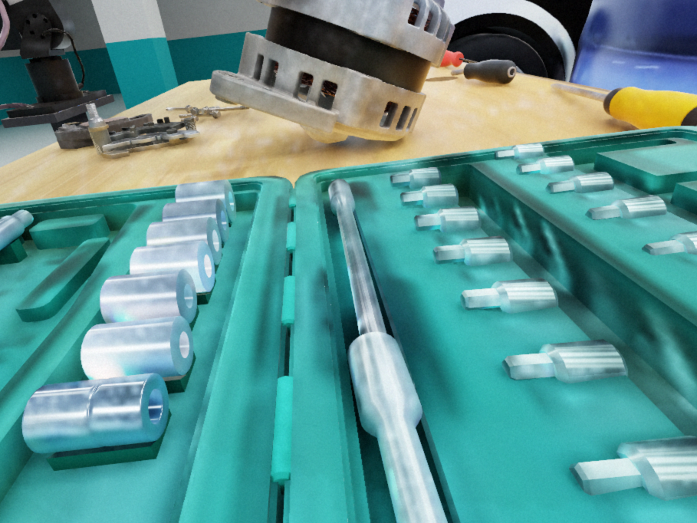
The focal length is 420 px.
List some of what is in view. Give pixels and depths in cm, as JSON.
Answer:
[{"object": "silver bar", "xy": [422, 504], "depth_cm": 5.6}, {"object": "grey alternator component", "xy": [288, 95], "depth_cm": 27.7}, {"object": "socket", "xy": [133, 414], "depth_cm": 7.3}, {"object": "yellow handled screwdriver", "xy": [649, 109], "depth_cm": 27.6}]

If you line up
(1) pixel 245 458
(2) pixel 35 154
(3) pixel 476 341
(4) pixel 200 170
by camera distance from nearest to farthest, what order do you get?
(1) pixel 245 458, (3) pixel 476 341, (4) pixel 200 170, (2) pixel 35 154

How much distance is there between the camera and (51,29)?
1.997ft

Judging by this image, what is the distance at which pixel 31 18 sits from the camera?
1.963 ft

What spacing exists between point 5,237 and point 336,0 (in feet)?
0.708

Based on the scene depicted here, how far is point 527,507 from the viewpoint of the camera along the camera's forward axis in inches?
2.29

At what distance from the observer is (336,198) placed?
0.159 meters

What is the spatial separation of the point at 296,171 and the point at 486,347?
23.1cm

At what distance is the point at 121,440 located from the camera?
7.4 cm

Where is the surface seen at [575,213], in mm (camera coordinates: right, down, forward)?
(73, -15, 139)

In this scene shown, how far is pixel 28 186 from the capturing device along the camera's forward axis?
0.321 metres

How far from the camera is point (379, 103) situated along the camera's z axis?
11.17 inches

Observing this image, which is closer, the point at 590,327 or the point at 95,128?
the point at 590,327

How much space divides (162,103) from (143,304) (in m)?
0.736

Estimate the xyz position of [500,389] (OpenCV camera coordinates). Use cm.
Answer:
(2.7, 2.3, 7.7)

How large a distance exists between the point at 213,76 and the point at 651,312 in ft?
0.863

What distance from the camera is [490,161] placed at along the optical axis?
7.79 inches

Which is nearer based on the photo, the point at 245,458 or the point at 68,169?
the point at 245,458
